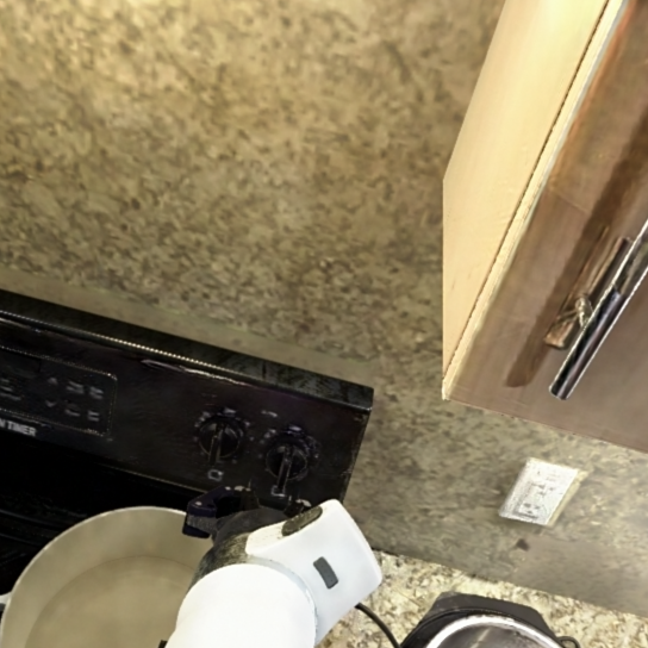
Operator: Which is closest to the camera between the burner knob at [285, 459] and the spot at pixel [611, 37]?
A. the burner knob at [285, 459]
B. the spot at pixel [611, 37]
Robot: B.
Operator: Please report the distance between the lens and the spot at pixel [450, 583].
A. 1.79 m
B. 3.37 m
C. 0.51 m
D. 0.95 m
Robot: D.
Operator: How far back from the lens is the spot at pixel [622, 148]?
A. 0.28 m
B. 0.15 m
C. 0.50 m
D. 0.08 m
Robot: A.
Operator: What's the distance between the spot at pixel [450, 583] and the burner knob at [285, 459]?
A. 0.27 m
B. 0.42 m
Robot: B.
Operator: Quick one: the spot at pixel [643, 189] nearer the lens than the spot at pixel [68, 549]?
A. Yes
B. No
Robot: A.
